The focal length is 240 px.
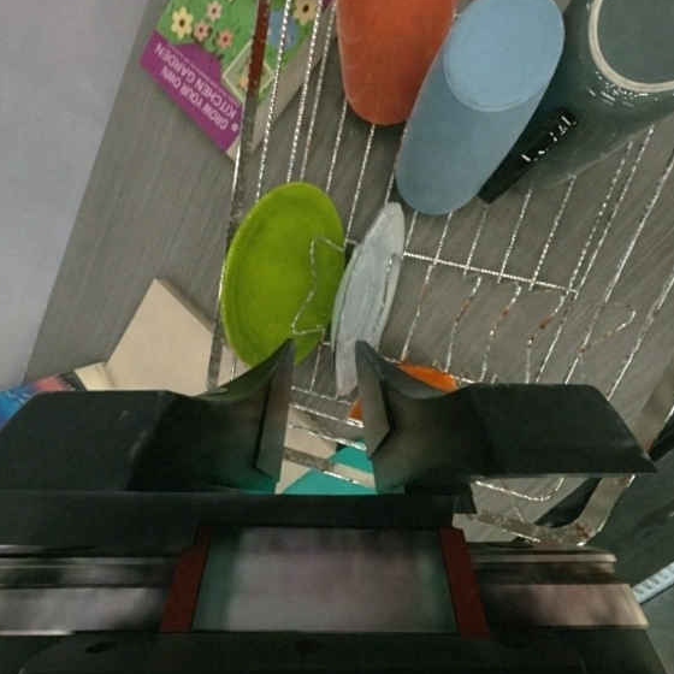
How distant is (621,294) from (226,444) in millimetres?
365

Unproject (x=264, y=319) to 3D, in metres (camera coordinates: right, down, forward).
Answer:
(-0.058, -0.015, 0.189)

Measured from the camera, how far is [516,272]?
24.6cm

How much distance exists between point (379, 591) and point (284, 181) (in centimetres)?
31.7

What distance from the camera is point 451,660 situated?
0.84 inches

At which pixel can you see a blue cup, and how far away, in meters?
(457, 120), 0.123 meters

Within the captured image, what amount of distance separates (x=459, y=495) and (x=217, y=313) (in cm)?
17.7

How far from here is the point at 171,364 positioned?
12.34 inches

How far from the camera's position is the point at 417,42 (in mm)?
146

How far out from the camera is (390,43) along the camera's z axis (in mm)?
145

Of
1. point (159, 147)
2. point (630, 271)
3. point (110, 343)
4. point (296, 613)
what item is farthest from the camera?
point (110, 343)

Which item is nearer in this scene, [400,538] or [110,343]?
[400,538]

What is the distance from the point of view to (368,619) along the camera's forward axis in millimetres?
23

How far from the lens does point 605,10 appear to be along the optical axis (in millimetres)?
115

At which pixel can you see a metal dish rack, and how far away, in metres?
(618, 202), 0.198 metres

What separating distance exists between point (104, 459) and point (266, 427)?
5.6 cm

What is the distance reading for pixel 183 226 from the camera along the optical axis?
28.8cm

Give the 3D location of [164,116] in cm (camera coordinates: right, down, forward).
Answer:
(-19.8, -25.5, 26.5)

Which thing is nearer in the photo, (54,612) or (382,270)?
(54,612)
